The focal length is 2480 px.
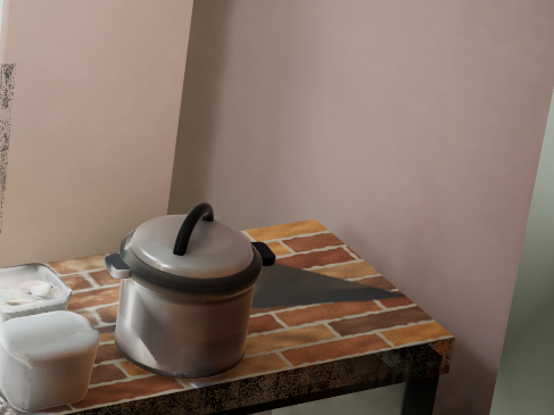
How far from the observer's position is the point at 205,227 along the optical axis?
4511 millimetres

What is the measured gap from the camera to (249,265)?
4472 mm

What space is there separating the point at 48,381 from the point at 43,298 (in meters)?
0.207

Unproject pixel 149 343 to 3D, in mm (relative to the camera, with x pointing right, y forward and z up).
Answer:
(-229, 4469, -246)

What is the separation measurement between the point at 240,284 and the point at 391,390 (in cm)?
52.0

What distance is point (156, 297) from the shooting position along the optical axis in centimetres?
442.4

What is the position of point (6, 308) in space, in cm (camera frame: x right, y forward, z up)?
(-47.6, 436.1, -17.8)

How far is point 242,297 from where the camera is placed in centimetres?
446.8

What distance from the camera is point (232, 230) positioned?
4535 mm

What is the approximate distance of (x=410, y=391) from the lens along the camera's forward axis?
15.670 ft

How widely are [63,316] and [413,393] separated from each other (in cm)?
77.2

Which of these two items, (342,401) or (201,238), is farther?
(342,401)

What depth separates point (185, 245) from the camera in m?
4.418

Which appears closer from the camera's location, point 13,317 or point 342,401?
point 13,317

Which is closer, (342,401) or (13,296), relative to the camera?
(13,296)

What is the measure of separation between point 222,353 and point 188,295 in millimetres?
156

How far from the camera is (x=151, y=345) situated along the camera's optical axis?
4.468 metres
